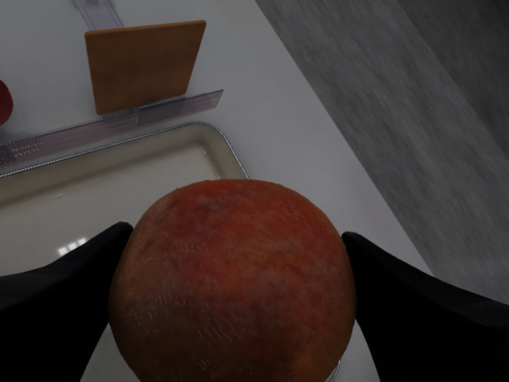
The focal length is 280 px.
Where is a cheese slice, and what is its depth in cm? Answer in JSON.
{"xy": [131, 56], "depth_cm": 20.0}
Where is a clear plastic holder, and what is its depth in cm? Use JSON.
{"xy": [40, 144], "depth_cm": 19.9}
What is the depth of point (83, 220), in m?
0.21
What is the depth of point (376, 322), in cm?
9.4
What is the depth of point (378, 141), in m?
1.63
